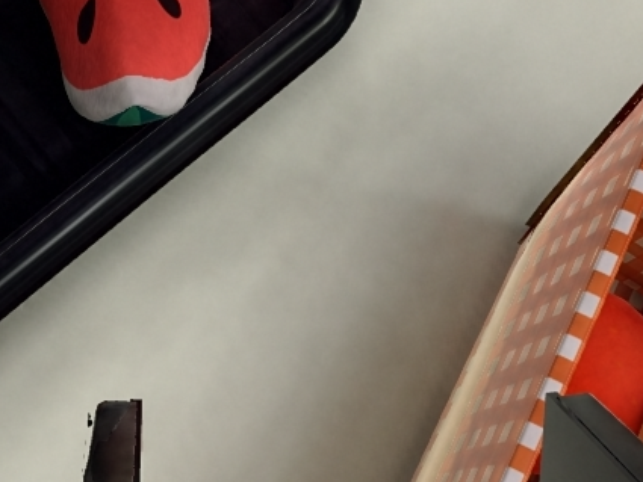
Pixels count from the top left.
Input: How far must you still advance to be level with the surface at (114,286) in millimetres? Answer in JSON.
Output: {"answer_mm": 142}
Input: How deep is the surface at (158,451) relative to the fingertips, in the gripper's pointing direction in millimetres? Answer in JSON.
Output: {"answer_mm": 124}
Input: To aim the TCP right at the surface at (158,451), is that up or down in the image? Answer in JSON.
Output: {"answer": "down"}
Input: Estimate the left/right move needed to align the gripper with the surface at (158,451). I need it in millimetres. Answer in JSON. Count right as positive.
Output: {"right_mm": -27}
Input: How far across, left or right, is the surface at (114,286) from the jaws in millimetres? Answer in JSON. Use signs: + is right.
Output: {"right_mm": -40}
